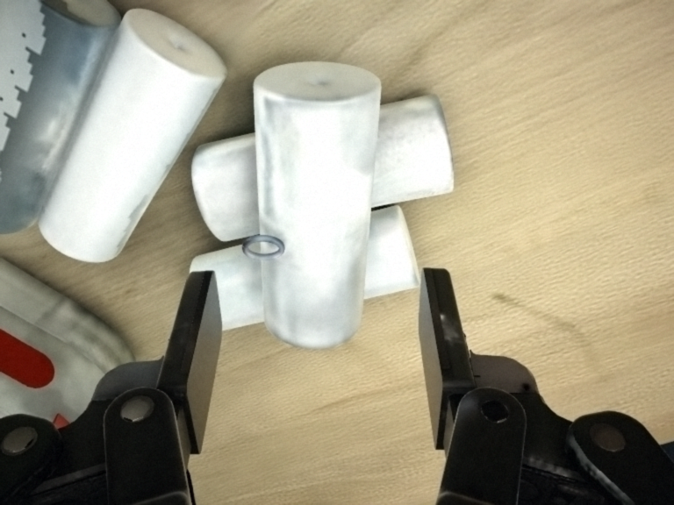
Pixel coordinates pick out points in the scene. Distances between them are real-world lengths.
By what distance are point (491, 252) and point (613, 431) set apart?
0.464ft

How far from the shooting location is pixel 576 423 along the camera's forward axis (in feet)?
0.347

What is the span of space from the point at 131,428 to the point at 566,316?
0.206 m

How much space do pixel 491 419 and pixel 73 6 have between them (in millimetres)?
149

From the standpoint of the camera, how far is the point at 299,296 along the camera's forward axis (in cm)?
17.7

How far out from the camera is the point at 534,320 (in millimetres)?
263

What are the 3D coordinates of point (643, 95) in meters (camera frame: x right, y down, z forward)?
(0.101, -0.052, 0.203)

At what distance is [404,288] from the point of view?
0.708 ft

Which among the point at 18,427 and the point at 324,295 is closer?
the point at 18,427

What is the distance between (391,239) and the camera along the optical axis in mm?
205

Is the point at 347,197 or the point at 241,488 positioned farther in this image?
the point at 241,488

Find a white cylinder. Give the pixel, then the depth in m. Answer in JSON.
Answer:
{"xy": [295, 165], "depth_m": 0.154}

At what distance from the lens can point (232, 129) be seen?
209 mm

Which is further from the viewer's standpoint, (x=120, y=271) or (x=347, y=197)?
(x=120, y=271)

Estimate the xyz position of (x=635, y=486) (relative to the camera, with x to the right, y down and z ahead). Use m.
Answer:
(0.047, 0.037, 0.096)

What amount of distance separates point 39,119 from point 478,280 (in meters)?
0.169

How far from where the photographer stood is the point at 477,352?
27.4 centimetres

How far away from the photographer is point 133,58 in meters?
0.166
